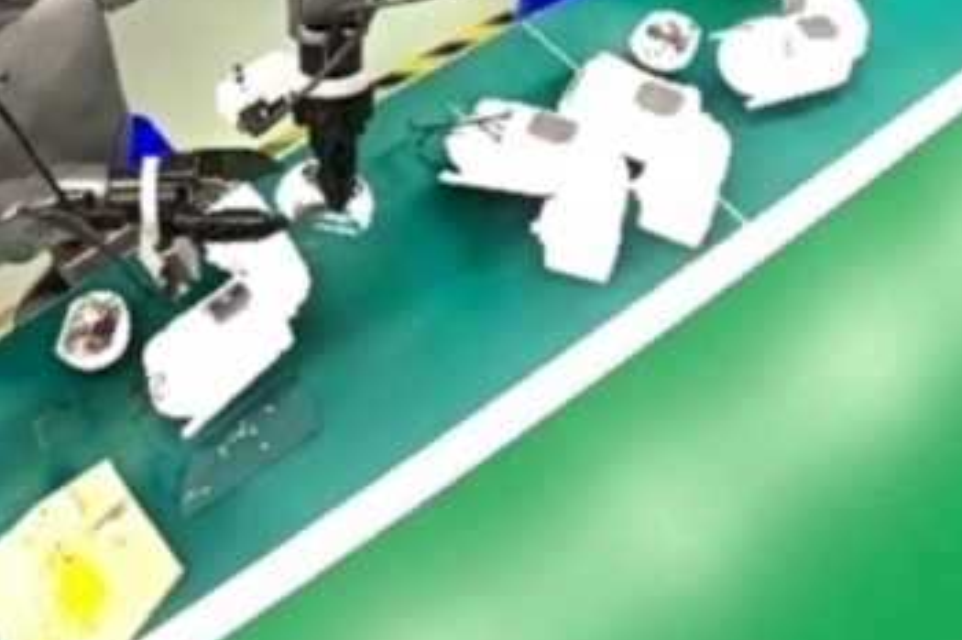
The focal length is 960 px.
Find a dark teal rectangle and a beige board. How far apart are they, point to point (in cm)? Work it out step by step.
Dark teal rectangle: pixel (207, 457), depth ≈ 83.5 cm
Beige board: pixel (114, 569), depth ≈ 78.8 cm
Gap in the image plane ≈ 12.2 cm
Depth gap = 83.5 − 78.8 = 4.7 cm
Distance = √(gap in the image plane² + depth gap²) = √(12.2² + 4.7²) = 13.1 cm
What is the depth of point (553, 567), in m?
0.741
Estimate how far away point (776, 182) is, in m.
0.903
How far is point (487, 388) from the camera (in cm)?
83.2
